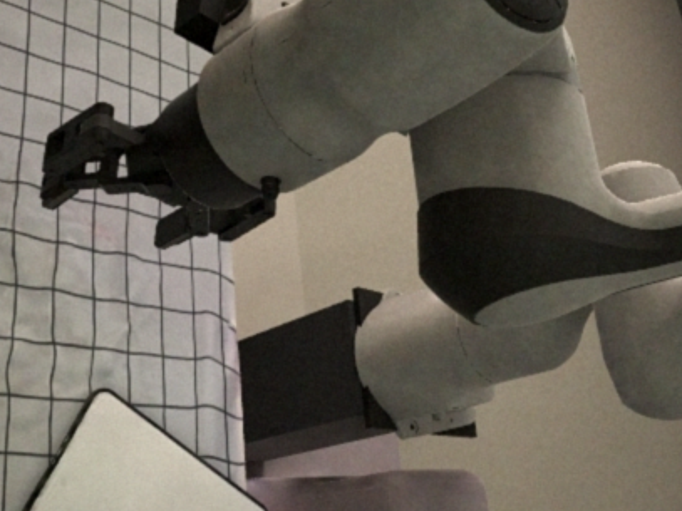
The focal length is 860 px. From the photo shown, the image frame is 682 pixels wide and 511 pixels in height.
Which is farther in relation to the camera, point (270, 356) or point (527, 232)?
point (270, 356)

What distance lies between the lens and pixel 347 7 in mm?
379

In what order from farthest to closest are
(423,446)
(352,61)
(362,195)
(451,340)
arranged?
(362,195)
(423,446)
(451,340)
(352,61)

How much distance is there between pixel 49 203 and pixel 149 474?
31.4 centimetres

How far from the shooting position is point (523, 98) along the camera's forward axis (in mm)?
426

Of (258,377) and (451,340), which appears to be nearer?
(451,340)

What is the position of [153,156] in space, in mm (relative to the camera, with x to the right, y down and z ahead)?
(-109, -58, 496)

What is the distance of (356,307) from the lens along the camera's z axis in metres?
1.04

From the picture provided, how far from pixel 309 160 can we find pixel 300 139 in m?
0.02

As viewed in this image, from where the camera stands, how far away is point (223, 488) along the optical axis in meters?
0.81

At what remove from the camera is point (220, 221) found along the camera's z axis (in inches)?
23.22

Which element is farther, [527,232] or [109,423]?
[109,423]

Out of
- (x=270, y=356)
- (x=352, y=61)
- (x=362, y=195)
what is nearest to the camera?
(x=352, y=61)

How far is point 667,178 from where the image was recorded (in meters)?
0.84

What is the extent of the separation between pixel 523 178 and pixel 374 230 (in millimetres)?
1769

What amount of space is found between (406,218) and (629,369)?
4.983 feet

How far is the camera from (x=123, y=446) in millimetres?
750

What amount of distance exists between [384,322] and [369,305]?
1.73 inches

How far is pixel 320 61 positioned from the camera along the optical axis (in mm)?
394

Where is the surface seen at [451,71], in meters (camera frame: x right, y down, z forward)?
(0.048, -0.081, 0.376)

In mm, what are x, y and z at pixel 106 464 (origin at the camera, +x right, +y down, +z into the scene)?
(-202, 180, 733)

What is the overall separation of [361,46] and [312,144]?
0.215ft

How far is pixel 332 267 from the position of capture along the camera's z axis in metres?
2.02
